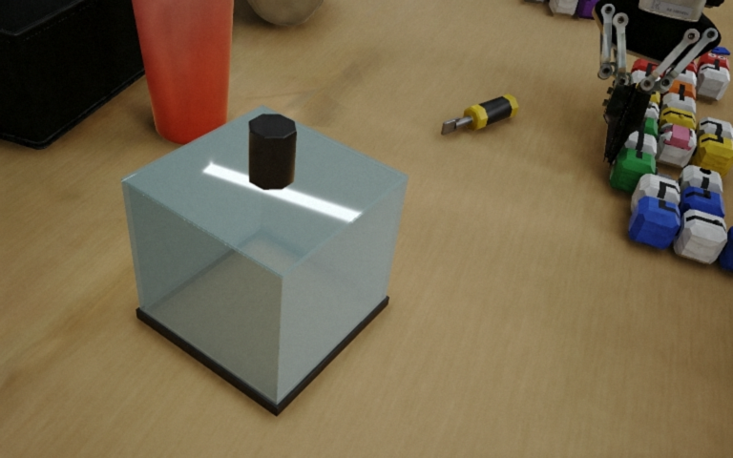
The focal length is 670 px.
How far away does the screwdriver at (485,117) sit from the point where this was shot?
57 centimetres

Which sits further from the lens, the blue white blocks at (669,210) or the pink block at (680,136)?
the pink block

From this photo, how wide is the translucent case at (277,260)?
15 centimetres

